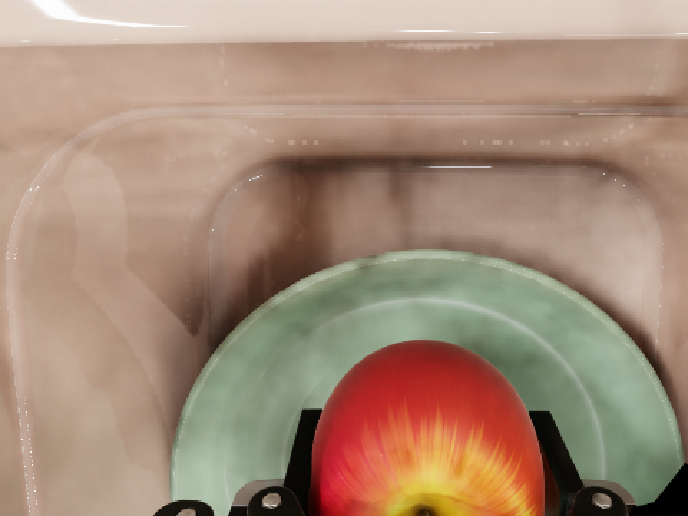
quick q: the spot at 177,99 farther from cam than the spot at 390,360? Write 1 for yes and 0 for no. 0
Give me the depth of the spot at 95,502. Approximately 17.1 centimetres
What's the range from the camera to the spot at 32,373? Approximately 14.4 centimetres
